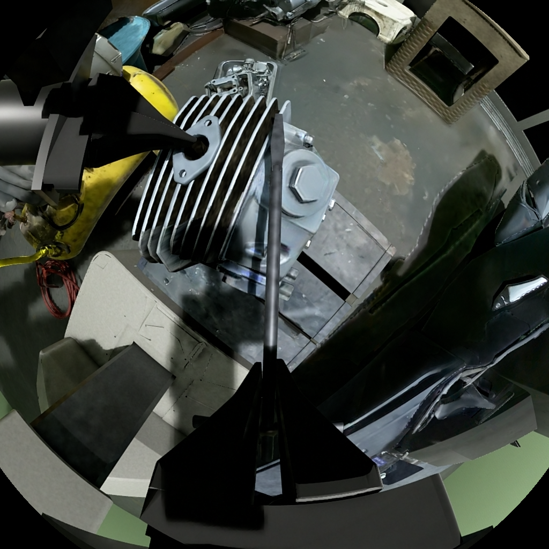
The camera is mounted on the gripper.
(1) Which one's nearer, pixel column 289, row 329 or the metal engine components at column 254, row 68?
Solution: pixel column 289, row 329
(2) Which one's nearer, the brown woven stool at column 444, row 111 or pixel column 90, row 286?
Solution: pixel column 90, row 286
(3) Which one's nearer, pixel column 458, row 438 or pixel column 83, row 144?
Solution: pixel column 83, row 144
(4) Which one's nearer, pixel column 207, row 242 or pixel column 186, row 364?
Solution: pixel column 207, row 242
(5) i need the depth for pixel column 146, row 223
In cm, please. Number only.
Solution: 17.1
